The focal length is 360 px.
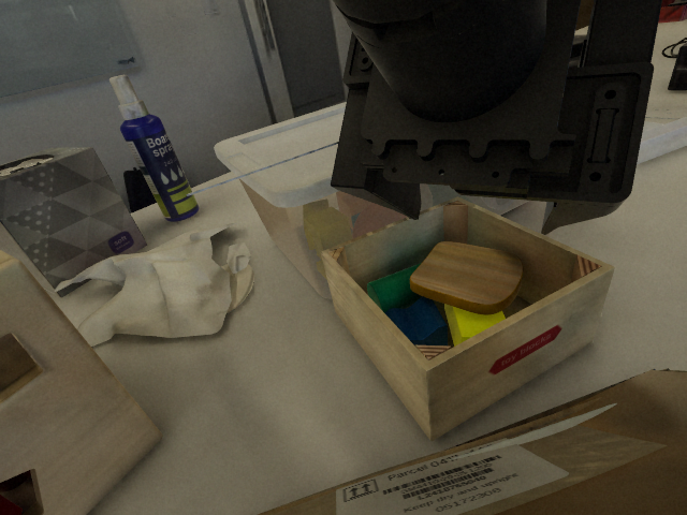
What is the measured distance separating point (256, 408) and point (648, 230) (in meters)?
0.365

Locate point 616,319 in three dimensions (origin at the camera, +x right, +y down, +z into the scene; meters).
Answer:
(0.189, 0.043, 0.249)

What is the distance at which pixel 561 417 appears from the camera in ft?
0.520

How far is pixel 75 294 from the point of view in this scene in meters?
0.405

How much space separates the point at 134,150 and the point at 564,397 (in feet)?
1.719

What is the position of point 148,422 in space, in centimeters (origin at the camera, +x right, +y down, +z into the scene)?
(-12.1, 10.2, 22.3)

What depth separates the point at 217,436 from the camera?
0.750 ft

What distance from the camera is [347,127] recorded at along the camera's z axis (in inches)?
7.33

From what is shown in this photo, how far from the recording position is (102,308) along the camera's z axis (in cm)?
34.9

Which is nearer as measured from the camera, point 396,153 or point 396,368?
point 396,153

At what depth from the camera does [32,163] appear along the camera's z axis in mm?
412

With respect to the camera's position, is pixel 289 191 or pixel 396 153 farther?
pixel 289 191

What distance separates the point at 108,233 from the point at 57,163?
9.0cm

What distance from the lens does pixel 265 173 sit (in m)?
0.263

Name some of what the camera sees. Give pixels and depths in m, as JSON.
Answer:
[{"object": "wooden block", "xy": [473, 278], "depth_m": 0.244}, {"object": "blue spray bottle", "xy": [142, 141], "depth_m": 0.458}, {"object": "crumpled sheet", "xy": [177, 303], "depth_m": 0.319}]

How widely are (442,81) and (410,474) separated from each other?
0.475 ft

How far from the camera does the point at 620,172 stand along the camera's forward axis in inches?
4.95

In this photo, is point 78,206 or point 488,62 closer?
point 488,62
